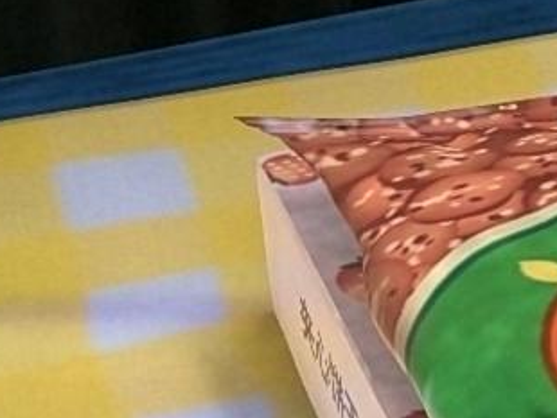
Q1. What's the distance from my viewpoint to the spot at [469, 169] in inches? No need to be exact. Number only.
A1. 37

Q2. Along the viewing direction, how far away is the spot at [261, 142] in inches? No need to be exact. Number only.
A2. 43

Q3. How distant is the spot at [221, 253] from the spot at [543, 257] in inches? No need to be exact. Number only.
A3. 6

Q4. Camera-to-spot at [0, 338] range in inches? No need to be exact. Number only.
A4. 41

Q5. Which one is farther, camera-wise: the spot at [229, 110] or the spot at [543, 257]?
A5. spot at [229, 110]

